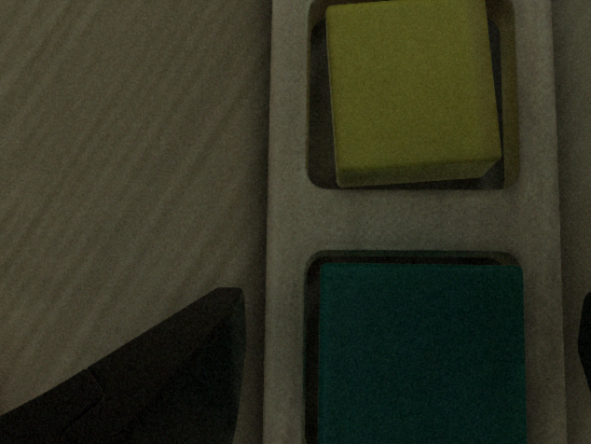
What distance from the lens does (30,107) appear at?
6.10 inches

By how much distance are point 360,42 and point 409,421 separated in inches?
2.67

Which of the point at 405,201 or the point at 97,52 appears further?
the point at 97,52

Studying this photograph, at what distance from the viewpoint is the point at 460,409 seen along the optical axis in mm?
115

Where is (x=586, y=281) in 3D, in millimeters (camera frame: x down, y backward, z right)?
(12, -144, 58)

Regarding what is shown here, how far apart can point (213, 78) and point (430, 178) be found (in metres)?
0.051

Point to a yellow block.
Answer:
(416, 106)

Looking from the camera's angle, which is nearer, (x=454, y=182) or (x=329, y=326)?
(x=329, y=326)

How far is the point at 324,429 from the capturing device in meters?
0.115

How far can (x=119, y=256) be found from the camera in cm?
14.9

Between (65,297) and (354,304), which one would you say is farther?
(65,297)

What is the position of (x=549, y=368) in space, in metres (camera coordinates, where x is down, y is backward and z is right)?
(0.026, -0.128, 0.045)

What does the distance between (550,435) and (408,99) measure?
0.213ft

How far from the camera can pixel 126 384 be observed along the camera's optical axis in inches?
2.87

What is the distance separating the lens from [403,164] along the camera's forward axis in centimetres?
12.9

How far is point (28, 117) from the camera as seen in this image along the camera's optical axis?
0.155 m

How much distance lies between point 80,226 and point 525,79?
94mm

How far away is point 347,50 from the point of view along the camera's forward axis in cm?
13.2
